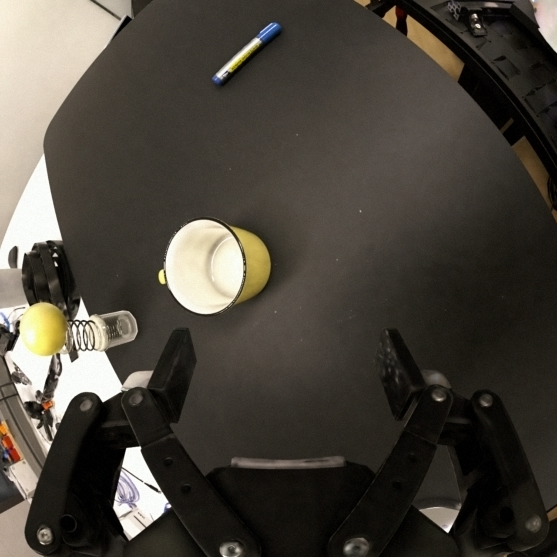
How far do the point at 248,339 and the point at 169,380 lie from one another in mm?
258

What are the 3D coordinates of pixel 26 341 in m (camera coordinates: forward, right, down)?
(0.243, -0.308, 0.077)

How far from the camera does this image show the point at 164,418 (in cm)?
7.4

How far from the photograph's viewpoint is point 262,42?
0.993 ft

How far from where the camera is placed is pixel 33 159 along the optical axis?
1015 mm

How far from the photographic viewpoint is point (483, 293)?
256 mm

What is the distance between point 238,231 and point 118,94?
43.5 cm

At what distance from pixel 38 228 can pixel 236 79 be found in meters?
0.64

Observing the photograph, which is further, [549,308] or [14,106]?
[14,106]

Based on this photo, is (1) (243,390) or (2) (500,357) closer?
(2) (500,357)

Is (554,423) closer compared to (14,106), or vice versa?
(554,423)

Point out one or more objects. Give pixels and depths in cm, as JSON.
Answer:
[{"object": "yellow enamel mug", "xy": [209, 284], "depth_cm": 33.6}, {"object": "lavender cable coil", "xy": [125, 501], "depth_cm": 51.9}]

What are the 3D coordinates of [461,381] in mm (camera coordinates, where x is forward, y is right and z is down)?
(267, 213, 120)

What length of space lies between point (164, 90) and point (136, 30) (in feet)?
0.88

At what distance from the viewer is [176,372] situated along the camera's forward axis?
0.10 metres

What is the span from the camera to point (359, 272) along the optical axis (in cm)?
30.0

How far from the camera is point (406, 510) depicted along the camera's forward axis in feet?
0.15

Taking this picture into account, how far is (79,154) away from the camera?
1.479 feet
